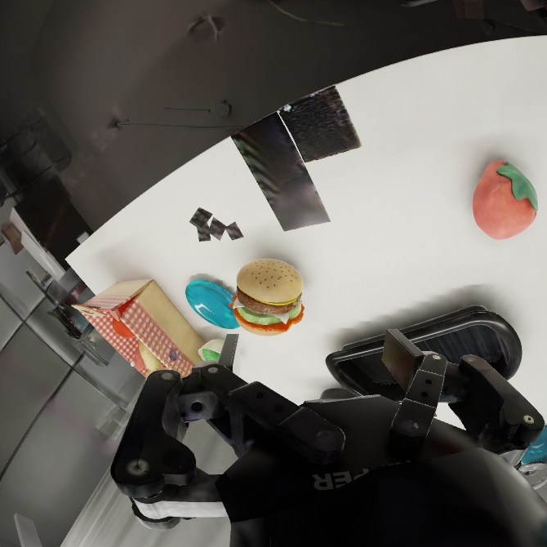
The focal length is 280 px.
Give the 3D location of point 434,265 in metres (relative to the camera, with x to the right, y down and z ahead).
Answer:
(0.151, -0.008, 0.235)

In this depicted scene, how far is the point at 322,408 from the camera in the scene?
8.8 cm

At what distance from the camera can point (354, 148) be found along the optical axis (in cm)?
19.6

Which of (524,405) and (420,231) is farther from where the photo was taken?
(420,231)

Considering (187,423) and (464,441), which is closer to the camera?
(464,441)

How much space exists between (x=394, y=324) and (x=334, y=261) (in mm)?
111

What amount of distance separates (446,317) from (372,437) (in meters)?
0.24

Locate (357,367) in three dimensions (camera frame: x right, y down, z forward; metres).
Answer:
(0.125, 0.139, 0.389)

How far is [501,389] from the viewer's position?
78 millimetres

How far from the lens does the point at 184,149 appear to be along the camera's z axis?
1.14m

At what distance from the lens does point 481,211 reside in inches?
6.08

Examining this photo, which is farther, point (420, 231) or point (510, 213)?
point (420, 231)

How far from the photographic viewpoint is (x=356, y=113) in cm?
17.7

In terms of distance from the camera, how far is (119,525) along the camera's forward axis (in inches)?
41.18

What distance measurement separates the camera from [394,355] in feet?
0.46

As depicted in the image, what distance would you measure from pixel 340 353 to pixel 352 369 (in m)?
0.07

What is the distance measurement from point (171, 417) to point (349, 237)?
0.22 meters

